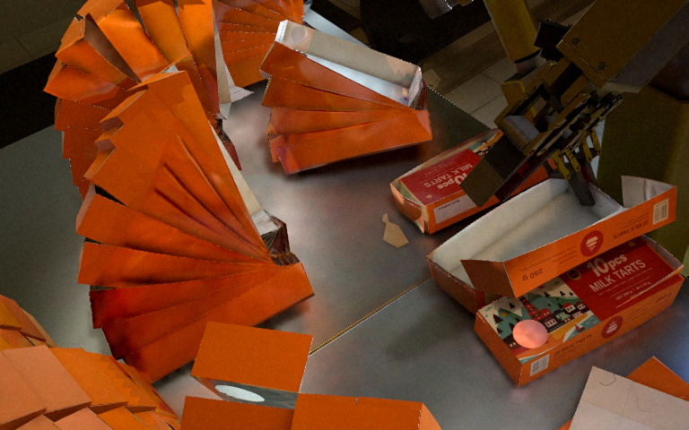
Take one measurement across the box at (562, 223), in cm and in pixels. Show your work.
True size ≈ 30.4 cm
Edge pixels: (436, 284), (652, 180)
Size in the image = √((652 - 436)² + (284 - 180)²) = 240 px
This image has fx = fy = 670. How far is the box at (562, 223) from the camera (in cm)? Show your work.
Depth = focal length × true size / size in the image = 670 × 30.4 / 240 = 84.9 cm
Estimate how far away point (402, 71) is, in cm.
119.6
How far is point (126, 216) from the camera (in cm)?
76.7
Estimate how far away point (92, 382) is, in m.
0.653
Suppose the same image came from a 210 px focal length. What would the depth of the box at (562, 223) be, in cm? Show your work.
Depth = focal length × true size / size in the image = 210 × 30.4 / 240 = 26.6 cm
